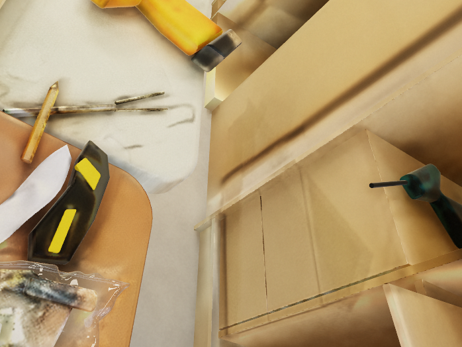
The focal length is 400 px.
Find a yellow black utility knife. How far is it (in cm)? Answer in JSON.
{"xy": [73, 205], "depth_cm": 34.2}
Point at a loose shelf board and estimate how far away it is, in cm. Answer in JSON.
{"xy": [437, 330], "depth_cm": 67.4}
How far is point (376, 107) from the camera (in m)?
0.960
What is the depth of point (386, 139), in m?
1.025
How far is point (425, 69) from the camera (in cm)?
94.7
